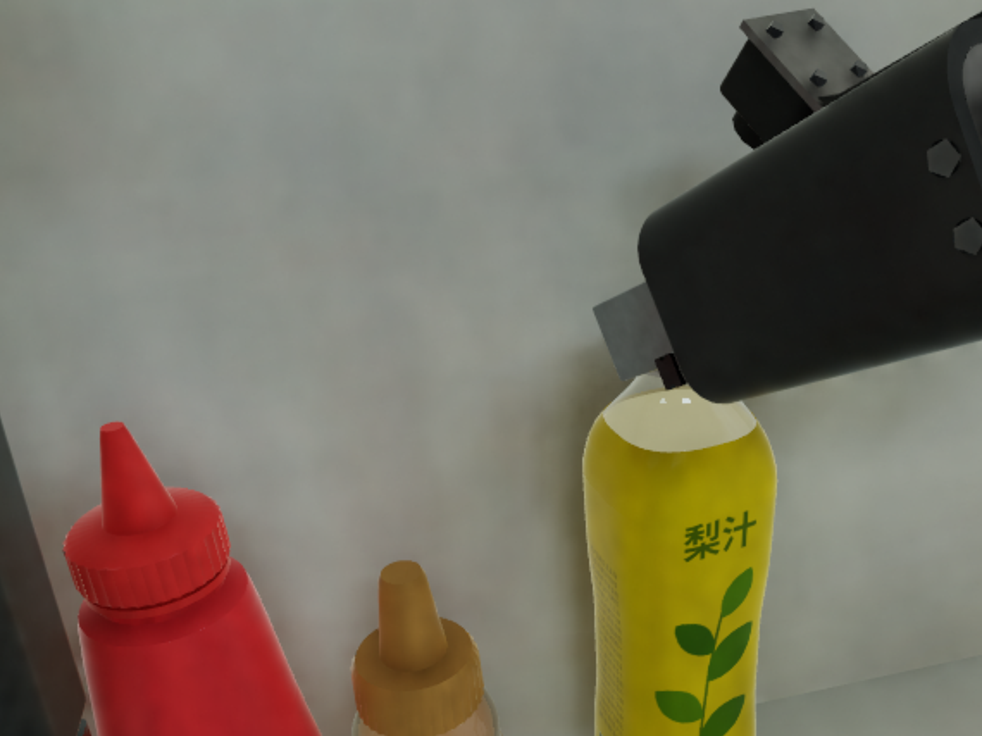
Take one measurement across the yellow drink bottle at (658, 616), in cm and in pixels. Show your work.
True size ~ 5.8 cm
Opposite edges: (594, 616), (761, 616)
Apparent size = 761 - 594 = 167 px
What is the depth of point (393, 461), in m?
0.347
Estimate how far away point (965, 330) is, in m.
0.153
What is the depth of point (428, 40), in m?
0.284
